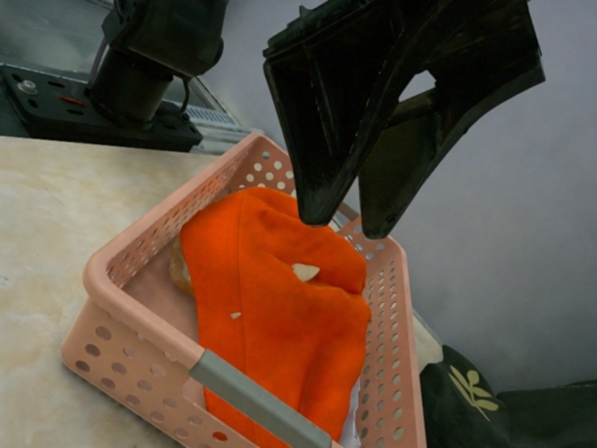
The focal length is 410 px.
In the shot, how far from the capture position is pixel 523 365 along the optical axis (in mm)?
528

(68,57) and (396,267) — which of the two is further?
(68,57)

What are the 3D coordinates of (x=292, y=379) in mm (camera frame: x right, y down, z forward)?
(-4, 108, 287)

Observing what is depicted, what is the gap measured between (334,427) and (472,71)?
0.23 m

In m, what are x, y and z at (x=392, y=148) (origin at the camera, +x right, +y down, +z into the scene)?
(0.054, -0.044, 0.237)

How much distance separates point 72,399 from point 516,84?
11.02 inches

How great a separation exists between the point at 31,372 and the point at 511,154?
20.99 inches

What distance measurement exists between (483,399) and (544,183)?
267mm

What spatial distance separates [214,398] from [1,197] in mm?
194

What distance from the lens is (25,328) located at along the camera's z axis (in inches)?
8.85

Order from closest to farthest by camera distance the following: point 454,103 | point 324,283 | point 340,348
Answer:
point 454,103, point 340,348, point 324,283

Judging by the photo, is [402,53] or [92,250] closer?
[402,53]

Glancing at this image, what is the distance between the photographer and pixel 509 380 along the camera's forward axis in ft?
1.76

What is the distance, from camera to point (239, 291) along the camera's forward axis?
289 millimetres

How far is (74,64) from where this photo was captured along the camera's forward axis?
0.54 meters

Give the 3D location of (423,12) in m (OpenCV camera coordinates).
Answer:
(0.044, -0.075, 0.146)

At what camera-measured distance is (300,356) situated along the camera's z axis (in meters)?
0.30

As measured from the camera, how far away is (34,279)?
248 millimetres

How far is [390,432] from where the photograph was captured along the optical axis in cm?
26.7

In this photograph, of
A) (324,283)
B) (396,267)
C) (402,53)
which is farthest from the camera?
(396,267)

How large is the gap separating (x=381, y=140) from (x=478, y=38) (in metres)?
0.07

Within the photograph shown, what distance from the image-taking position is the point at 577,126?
47.9 centimetres

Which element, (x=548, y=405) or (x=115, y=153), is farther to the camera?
(x=548, y=405)
